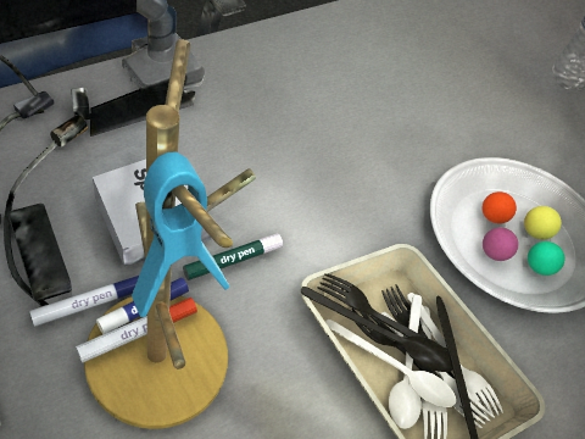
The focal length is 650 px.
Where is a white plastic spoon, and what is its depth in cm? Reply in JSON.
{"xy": [405, 410], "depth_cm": 63.3}
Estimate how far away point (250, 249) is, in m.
0.728
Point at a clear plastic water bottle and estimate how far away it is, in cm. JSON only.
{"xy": [574, 64], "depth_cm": 94.5}
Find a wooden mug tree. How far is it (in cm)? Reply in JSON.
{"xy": [150, 378], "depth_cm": 63.1}
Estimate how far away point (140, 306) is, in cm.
45.4
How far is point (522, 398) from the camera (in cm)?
65.7
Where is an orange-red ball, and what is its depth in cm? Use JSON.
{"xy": [495, 209], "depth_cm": 78.3}
